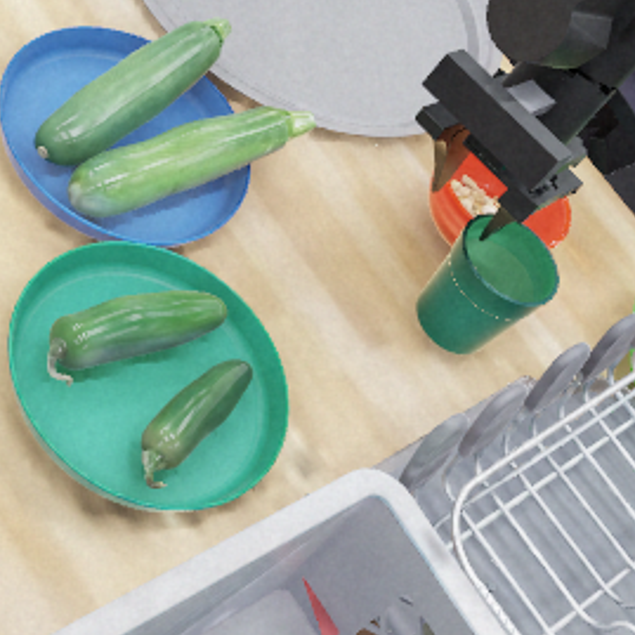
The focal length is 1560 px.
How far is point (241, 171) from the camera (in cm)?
109.5
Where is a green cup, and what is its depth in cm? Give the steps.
Pixel: (485, 289)
Edge pixels: (430, 339), (536, 233)
Apparent span = sqrt((536 - 430)**2 + (339 - 233)**2) = 150 px
Physical span ~ 10.4 cm
Depth = focal length * physical span / apparent span = 1560 * 10.4 / 150 = 108.2 cm
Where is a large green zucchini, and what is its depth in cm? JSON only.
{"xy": [260, 128], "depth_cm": 107.4}
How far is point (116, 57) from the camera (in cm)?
112.9
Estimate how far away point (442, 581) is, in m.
0.820
